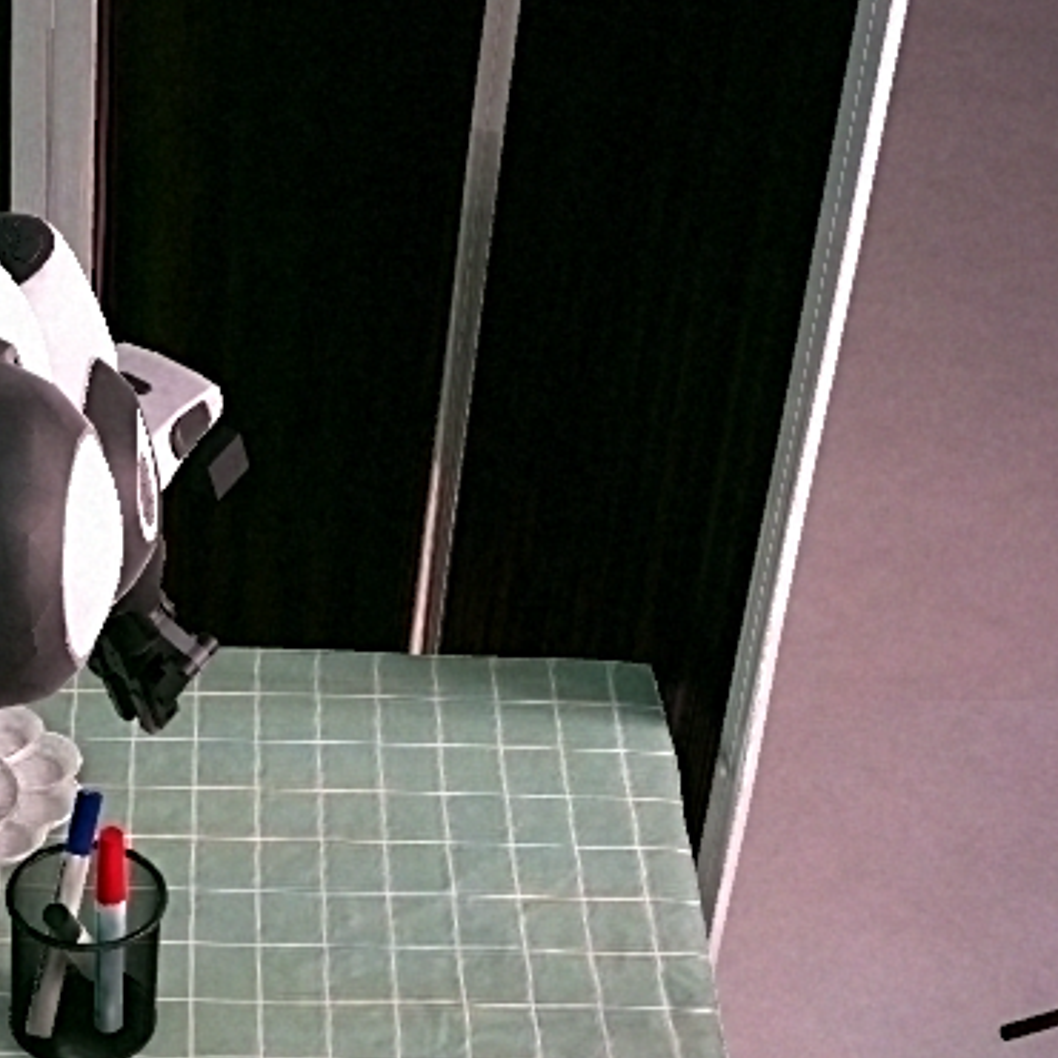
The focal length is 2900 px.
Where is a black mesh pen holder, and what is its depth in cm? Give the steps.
Position in the image: (87, 1027)
Endpoints: (11, 956), (157, 956)
Apparent span = 157 - 11 = 146 px
True span ≈ 8.0 cm
Depth = focal length × true span / apparent span = 2900 × 8.0 / 146 = 158.9 cm
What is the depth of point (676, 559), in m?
1.984
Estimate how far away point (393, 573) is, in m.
2.399
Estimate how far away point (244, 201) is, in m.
2.015
